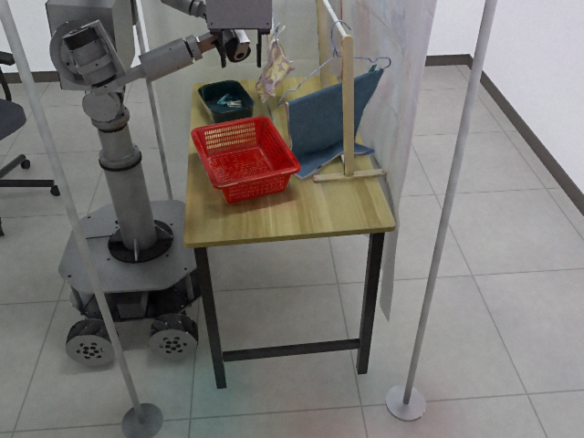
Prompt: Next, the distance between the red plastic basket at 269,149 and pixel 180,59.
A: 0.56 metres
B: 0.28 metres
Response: A

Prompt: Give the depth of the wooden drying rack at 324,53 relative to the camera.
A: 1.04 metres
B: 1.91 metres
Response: B

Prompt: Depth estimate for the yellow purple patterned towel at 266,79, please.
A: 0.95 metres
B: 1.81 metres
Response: B

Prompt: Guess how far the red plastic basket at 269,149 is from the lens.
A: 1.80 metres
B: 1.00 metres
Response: A

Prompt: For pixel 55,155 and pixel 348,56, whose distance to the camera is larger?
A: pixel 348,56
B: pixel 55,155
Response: A

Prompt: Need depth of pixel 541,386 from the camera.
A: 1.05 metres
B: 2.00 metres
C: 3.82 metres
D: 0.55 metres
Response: B

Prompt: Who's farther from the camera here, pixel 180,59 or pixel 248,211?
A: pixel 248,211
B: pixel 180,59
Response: A

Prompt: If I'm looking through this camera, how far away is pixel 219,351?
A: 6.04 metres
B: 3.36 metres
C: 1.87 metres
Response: C

